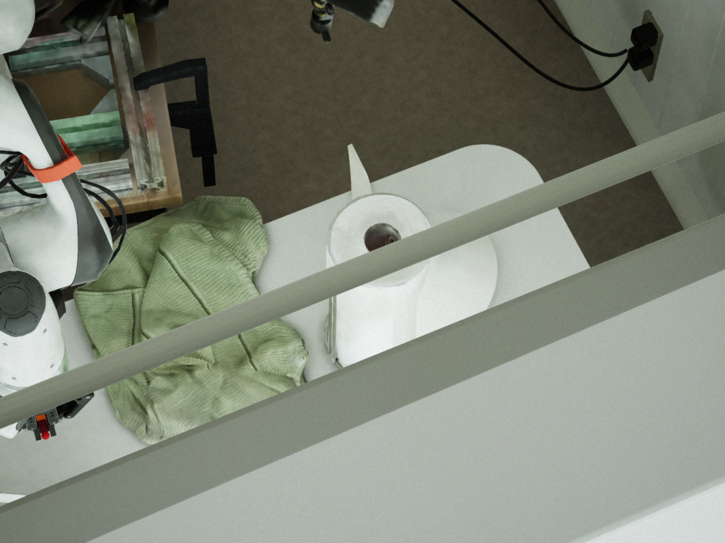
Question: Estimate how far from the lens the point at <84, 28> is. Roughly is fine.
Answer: Roughly 3.2 m

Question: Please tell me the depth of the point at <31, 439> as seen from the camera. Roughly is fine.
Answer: Roughly 3.0 m

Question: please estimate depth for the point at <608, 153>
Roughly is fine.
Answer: Roughly 4.0 m

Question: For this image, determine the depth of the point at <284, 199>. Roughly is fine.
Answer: Roughly 4.0 m

